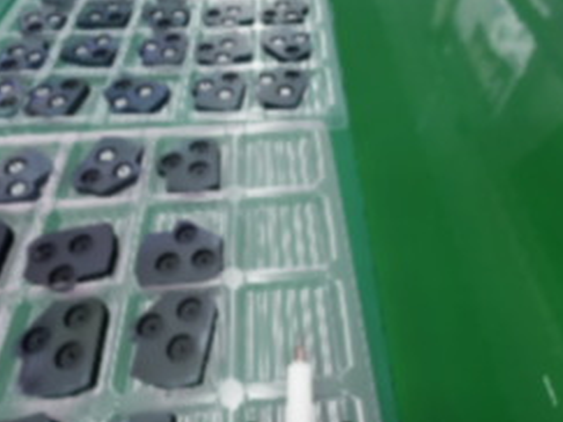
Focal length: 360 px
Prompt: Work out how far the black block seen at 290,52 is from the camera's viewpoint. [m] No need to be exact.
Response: 0.32 m

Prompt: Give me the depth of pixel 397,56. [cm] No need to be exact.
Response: 33 cm

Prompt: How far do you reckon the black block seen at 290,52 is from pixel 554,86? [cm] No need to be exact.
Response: 22 cm

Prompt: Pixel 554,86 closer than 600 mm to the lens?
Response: yes

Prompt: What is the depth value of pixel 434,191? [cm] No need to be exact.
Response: 24 cm

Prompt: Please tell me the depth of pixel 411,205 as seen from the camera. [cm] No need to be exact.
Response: 23 cm

